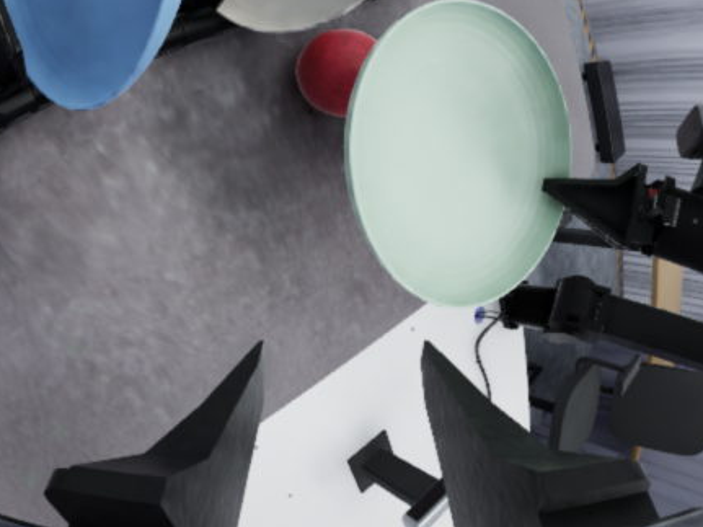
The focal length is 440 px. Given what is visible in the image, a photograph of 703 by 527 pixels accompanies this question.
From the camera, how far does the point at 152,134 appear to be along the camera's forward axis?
0.968 ft

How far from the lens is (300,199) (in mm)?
383

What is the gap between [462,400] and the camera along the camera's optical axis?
0.11 metres

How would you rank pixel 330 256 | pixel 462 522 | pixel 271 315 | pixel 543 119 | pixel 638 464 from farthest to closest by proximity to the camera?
pixel 330 256 > pixel 271 315 > pixel 543 119 > pixel 462 522 > pixel 638 464

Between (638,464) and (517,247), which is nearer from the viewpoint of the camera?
(638,464)

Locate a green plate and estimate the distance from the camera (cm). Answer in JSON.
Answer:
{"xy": [424, 141], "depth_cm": 26.8}

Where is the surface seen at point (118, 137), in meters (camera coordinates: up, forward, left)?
(0.095, 0.279, 0.167)

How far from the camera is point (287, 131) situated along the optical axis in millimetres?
368

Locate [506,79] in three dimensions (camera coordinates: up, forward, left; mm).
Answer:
(137, 291, -114)

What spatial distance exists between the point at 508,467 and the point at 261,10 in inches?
12.68

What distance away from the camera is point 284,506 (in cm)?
40.1

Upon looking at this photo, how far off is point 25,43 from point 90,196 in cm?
12.2

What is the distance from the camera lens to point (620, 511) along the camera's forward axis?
0.07 meters

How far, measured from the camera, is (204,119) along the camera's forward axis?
320 mm

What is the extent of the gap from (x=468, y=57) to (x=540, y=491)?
276mm

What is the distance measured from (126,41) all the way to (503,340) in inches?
23.77

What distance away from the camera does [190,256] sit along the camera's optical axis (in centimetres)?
32.4

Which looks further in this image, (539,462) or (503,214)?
(503,214)
